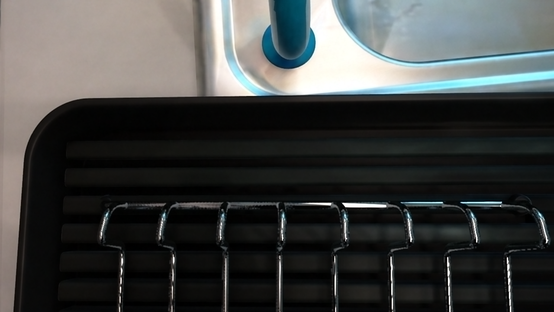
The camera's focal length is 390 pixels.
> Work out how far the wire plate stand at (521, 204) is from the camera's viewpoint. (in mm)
161 mm
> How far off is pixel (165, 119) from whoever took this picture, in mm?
202 mm
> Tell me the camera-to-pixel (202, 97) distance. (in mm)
182 mm
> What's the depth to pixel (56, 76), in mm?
249 mm
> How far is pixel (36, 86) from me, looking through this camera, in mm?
249 mm
